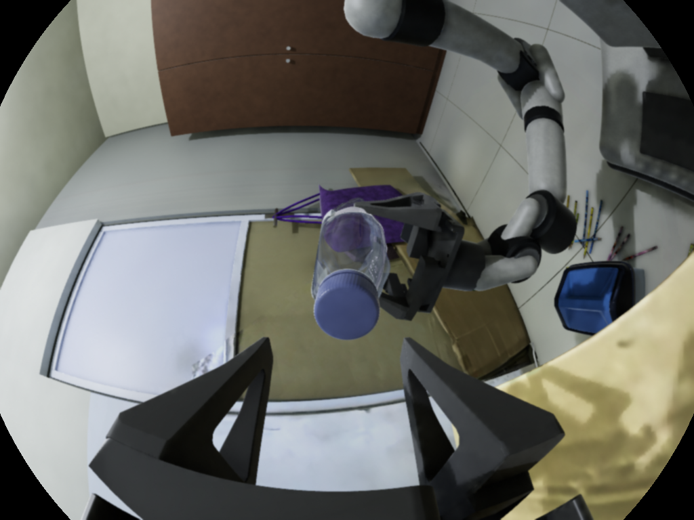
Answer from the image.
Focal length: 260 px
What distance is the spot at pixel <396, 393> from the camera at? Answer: Approx. 756 mm.
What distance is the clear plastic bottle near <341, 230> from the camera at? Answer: Approx. 154 mm.
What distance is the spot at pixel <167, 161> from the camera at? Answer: Approx. 1366 mm.
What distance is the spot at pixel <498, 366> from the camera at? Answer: Approx. 764 mm.
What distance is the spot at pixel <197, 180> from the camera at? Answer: Approx. 1259 mm.
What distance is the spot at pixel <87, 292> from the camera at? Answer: Approx. 780 mm.
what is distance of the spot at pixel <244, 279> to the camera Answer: Approx. 959 mm.
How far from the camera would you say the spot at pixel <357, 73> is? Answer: Approx. 1315 mm.
